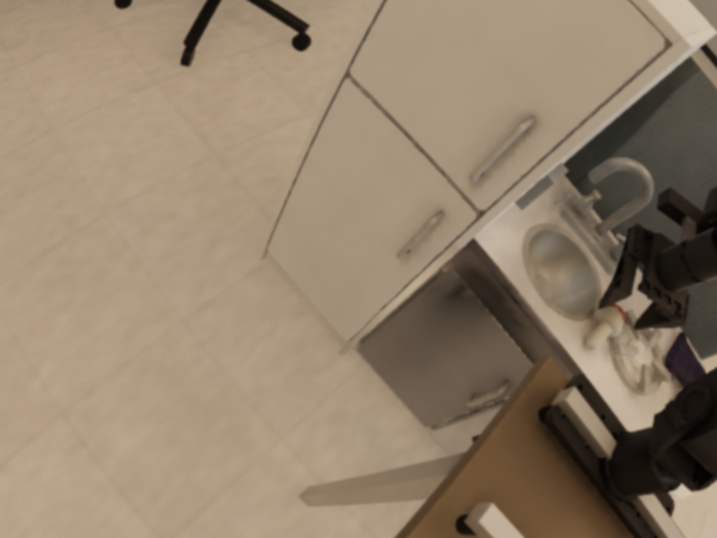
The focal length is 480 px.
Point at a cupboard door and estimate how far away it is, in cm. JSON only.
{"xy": [434, 344], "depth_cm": 81.0}
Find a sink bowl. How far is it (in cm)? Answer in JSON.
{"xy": [551, 269], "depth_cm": 75.7}
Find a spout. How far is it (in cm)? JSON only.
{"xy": [620, 164], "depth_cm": 61.9}
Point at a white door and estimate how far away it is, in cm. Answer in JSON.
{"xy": [353, 211], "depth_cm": 73.2}
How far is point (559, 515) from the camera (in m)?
0.422
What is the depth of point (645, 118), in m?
0.673
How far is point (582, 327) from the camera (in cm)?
67.1
